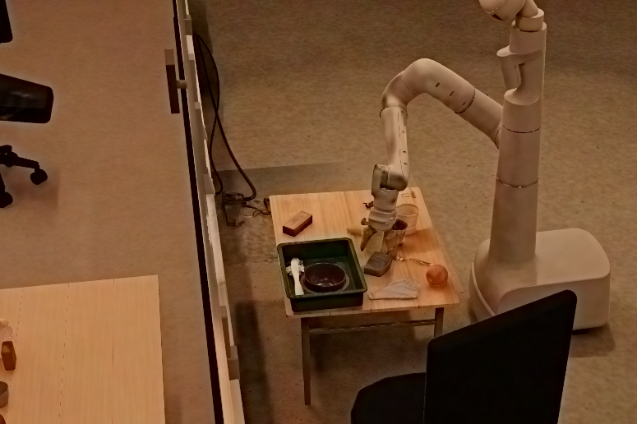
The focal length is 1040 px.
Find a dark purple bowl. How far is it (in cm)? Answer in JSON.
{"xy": [329, 283], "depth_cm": 358.6}
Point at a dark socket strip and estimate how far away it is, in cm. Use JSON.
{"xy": [236, 203], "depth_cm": 483.5}
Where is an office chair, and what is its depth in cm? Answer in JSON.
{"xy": [477, 374], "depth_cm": 254.3}
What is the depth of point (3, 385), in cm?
306.8
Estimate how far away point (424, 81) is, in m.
3.613
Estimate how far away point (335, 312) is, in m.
3.496
